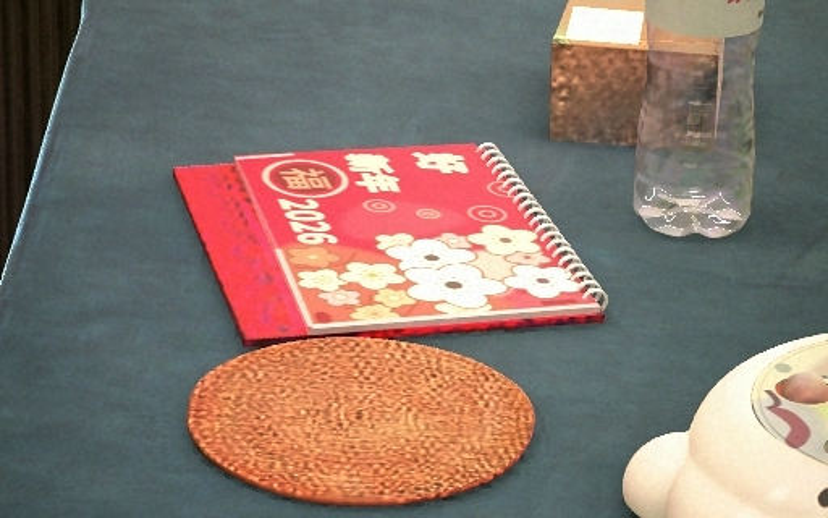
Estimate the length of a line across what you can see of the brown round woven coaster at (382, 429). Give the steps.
Actual size ≈ 15.6 cm
Edge pixels: (186, 421), (535, 421)
Apparent size = 535 − 186 = 349 px
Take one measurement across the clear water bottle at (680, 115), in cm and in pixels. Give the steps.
Actual size ≈ 5.9 cm
Edge pixels: (640, 113), (754, 120)
Apparent size = √((754 − 640)² + (120 − 113)²) = 114 px
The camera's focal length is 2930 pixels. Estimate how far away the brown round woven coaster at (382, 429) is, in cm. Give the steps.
Distance from the camera = focal length × actual size / apparent size = 2930 × 15.6 / 349 = 131.0 cm
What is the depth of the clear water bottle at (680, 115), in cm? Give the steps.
Distance from the camera = focal length × actual size / apparent size = 2930 × 5.9 / 114 = 151.6 cm
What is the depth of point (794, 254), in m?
1.51
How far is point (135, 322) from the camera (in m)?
1.40
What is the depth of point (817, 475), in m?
1.19
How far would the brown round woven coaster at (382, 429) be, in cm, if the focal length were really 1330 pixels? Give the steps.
Distance from the camera = focal length × actual size / apparent size = 1330 × 15.6 / 349 = 59.4 cm
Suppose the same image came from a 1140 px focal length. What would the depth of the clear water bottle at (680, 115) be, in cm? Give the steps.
Distance from the camera = focal length × actual size / apparent size = 1140 × 5.9 / 114 = 59.0 cm
